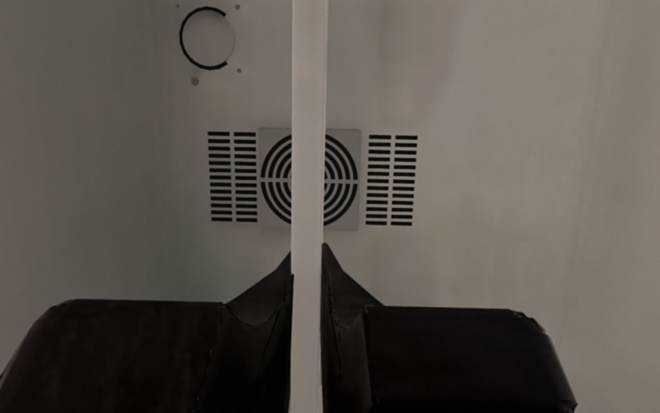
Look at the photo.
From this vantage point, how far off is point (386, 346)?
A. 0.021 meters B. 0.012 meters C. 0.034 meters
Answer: C
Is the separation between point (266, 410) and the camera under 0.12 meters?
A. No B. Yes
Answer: B
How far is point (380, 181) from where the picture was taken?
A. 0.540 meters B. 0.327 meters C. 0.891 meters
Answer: B
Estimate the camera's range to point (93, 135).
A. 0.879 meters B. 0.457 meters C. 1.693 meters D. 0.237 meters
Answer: D
